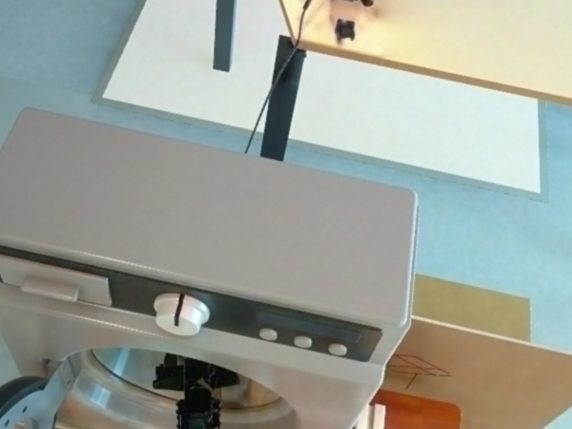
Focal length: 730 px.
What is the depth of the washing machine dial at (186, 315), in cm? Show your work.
True span ≈ 4.9 cm
Opposite edges: (153, 305), (205, 322)
Span in the image = √((205 − 153)² + (322 − 305)²) = 55 px
Distance from the camera = focal length × true span / span in the image = 730 × 4.9 / 55 = 65.0 cm
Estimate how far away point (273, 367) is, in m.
0.687
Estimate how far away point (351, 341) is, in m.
0.644
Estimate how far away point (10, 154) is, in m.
0.659
